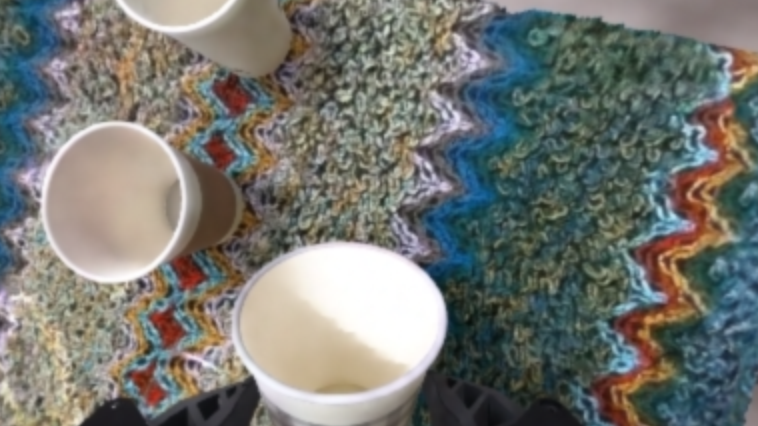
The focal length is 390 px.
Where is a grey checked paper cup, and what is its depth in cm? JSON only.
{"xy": [365, 371], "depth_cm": 19.5}
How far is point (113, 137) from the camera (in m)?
0.19
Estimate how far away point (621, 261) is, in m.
0.23
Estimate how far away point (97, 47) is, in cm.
27.7
